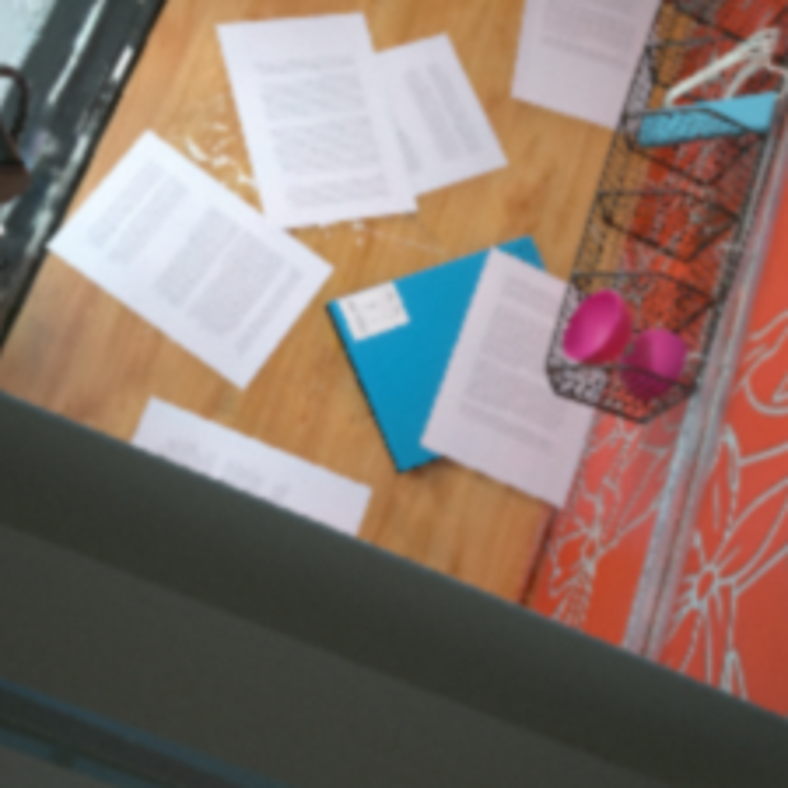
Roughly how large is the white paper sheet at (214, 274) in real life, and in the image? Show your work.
True size ≈ 29.2 cm
Edge pixels: (98, 189), (287, 328)
Size in pixels = √((287 − 98)² + (328 − 189)²) = 235 px
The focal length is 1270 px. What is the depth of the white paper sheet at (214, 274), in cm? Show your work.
Depth = focal length × true size ÷ size in pixels = 1270 × 29.2 ÷ 235 = 157.8 cm
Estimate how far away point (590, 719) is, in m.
0.809
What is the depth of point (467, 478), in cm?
164.1
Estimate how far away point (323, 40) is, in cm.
173.0
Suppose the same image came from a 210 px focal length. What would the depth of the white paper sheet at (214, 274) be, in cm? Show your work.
Depth = focal length × true size ÷ size in pixels = 210 × 29.2 ÷ 235 = 26.1 cm
